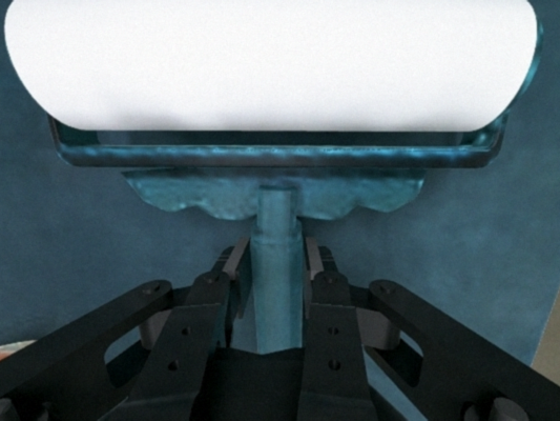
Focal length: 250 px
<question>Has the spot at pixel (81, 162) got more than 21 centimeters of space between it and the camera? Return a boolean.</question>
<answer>false</answer>
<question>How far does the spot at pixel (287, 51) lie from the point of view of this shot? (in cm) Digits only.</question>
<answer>7</answer>
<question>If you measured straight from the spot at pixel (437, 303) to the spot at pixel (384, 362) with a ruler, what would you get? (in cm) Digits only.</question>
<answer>10</answer>
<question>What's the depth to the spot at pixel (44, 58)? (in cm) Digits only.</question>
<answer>8</answer>
